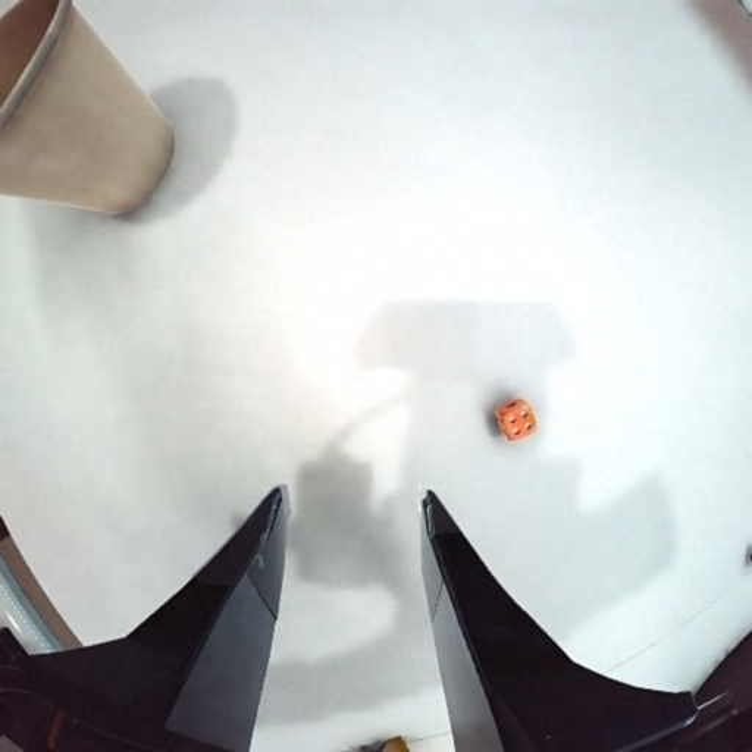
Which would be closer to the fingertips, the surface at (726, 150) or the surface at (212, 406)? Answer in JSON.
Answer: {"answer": "surface at (212, 406)"}
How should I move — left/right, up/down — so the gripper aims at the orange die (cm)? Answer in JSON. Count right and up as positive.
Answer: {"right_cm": 5.5, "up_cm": 0.5}
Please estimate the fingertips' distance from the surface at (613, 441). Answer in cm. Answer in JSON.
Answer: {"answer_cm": 11.4}
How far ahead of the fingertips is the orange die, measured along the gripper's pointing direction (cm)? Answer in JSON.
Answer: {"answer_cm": 2.9}
